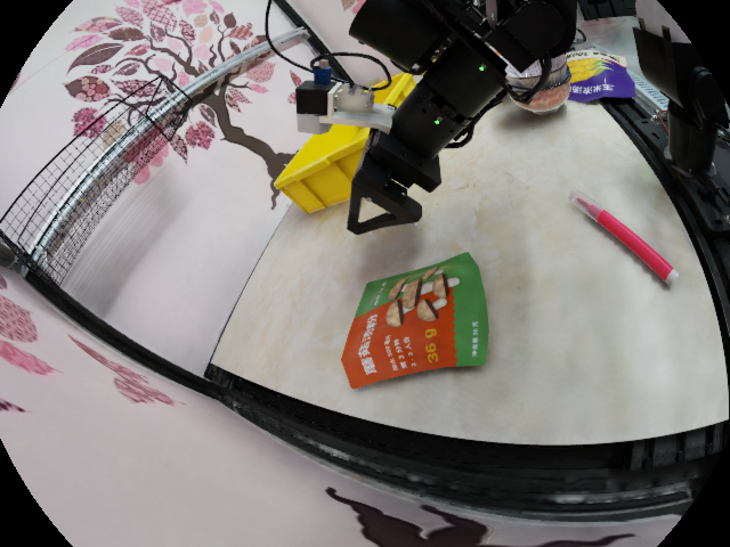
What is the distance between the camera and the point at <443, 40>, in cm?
14.6
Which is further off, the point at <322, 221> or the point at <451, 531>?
point at <322, 221>
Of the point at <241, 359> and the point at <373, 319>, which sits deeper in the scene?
point at <241, 359>
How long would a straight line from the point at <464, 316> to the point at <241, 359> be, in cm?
35.4
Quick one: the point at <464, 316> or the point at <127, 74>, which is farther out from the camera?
point at <127, 74>
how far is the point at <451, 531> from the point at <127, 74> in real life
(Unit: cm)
91.5
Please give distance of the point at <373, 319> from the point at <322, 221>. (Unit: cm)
28.1
